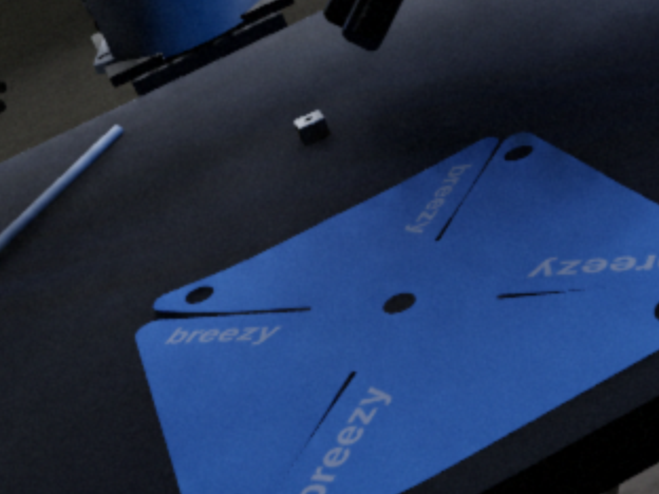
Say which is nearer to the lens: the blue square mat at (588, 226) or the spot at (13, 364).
That's the blue square mat at (588, 226).
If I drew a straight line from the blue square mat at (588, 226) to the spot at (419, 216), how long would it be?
Best guess: 0.092 meters.
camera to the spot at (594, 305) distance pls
0.390 meters or so.
